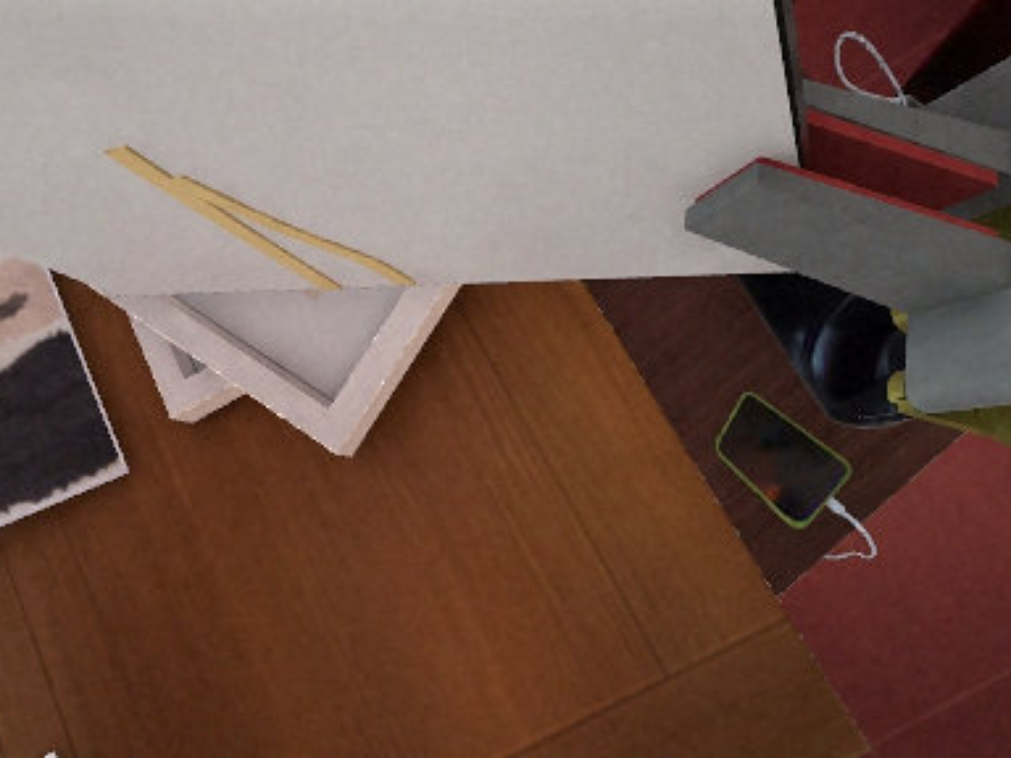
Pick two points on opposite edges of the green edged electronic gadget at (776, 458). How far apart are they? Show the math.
True size ≈ 7.1 cm
Opposite edges: (750, 489), (802, 429)
Size in the image = √((802 − 750)² + (489 − 429)²) = 79 px
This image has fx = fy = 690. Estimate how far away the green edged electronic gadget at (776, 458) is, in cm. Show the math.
Distance = focal length × true size / size in the image = 690 × 7.1 / 79 = 62.0 cm
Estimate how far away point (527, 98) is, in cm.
12.6
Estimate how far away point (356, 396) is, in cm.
32.9
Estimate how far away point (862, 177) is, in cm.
14.6
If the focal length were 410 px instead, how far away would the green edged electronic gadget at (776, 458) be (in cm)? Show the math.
Distance = focal length × true size / size in the image = 410 × 7.1 / 79 = 36.8 cm
